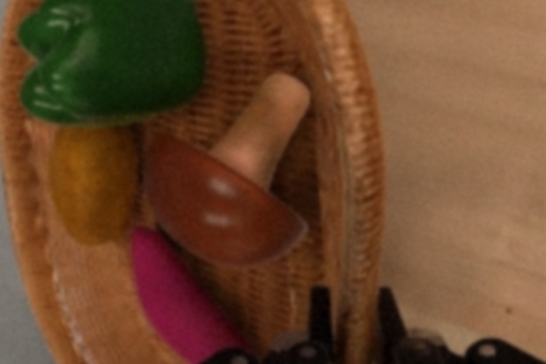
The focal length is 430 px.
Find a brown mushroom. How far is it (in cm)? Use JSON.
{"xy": [234, 216], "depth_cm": 14.0}
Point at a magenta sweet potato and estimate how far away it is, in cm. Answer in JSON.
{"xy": [167, 288], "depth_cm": 21.0}
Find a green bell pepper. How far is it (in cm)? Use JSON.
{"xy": [100, 68], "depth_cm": 15.0}
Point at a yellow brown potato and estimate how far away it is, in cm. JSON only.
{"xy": [93, 186], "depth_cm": 21.4}
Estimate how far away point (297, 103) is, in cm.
16.9
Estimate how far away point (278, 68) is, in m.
0.19
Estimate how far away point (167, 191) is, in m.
0.14
